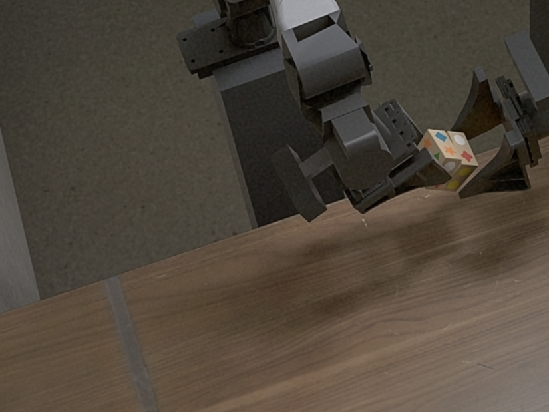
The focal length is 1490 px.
Is it the point at x=31, y=53 or the point at x=11, y=244 that's farther from the camera? the point at x=31, y=53
please estimate depth for the point at x=332, y=376 ~1.73 m
Could you estimate how far the point at x=30, y=261 is from the camera? ~2.90 m
I want to know how far the point at x=28, y=219 is from the camera. ~2.97 m
How far is the point at x=30, y=183 from me, looking through this camera? ~3.02 m
